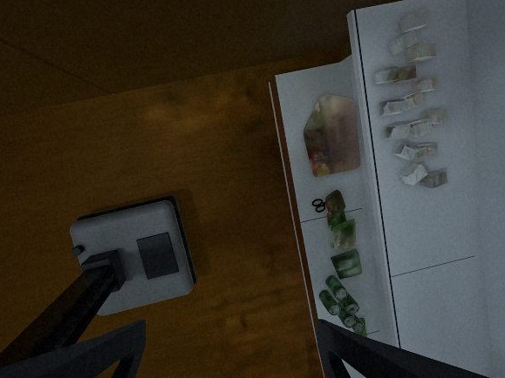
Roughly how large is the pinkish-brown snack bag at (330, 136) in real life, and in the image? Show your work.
Real size ≈ 37.3 cm
Edge pixels: (326, 94), (334, 173)
Size in the image = √((334 - 326)² + (173 - 94)²) = 79 px
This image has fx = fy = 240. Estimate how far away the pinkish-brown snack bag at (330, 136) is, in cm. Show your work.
Distance from the camera = focal length × real size / size in the image = 240 × 37.3 / 79 = 113.3 cm
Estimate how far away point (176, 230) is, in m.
1.128
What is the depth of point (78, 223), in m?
1.088
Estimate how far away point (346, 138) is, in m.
1.132
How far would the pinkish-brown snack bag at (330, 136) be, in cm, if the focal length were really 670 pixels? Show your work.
Distance from the camera = focal length × real size / size in the image = 670 × 37.3 / 79 = 316.3 cm
